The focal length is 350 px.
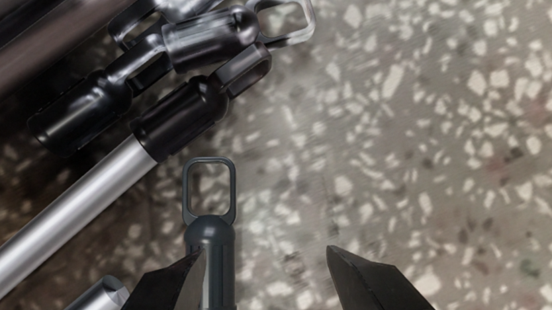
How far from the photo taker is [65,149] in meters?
0.179

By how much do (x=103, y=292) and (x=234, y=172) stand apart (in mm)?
89

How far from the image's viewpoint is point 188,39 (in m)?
0.181

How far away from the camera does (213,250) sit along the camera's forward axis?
0.165m

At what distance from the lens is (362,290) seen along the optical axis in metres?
0.090

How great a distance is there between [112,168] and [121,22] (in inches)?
3.00

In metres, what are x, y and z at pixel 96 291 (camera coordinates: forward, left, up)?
(0.168, 0.091, -0.069)

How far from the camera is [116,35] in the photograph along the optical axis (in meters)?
0.180

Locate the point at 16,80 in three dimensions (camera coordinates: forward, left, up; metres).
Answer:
(0.183, 0.141, 0.040)

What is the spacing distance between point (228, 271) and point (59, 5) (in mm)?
167

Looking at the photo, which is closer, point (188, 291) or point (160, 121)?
point (188, 291)

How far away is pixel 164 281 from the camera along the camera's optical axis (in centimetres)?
9.0

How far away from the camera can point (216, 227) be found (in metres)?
0.169

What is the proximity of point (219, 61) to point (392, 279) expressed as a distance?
147 millimetres

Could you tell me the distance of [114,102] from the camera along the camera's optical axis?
17.9 centimetres

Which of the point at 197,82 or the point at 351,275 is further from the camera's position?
the point at 197,82

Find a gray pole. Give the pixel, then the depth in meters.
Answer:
[134, 158], 0.177 meters
